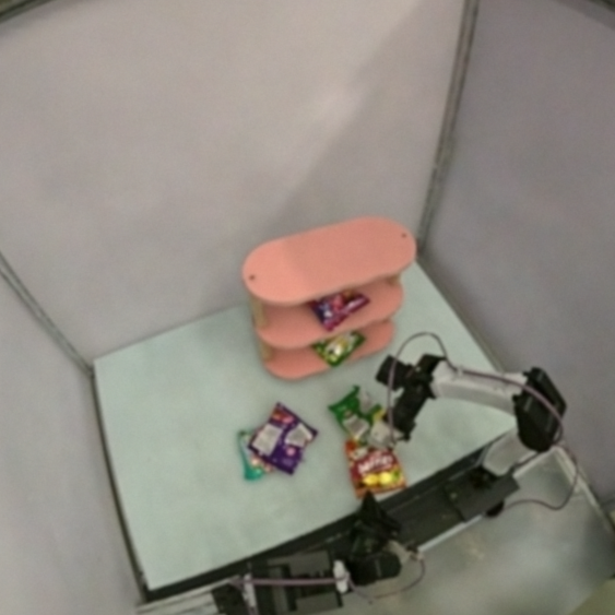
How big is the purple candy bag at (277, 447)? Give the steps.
True size ≈ 14.9 cm
Edges: (266, 464), (299, 417)
Apparent size = √((299 − 266)² + (464 − 417)²) = 57 px
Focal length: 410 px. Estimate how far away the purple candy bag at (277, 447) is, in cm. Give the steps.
Depth = focal length × true size ÷ apparent size = 410 × 14.9 ÷ 57 = 107.2 cm
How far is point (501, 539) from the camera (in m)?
0.893
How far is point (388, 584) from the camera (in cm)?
85.6
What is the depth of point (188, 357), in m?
1.188
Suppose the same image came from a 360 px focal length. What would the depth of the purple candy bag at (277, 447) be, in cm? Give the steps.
Depth = focal length × true size ÷ apparent size = 360 × 14.9 ÷ 57 = 94.1 cm
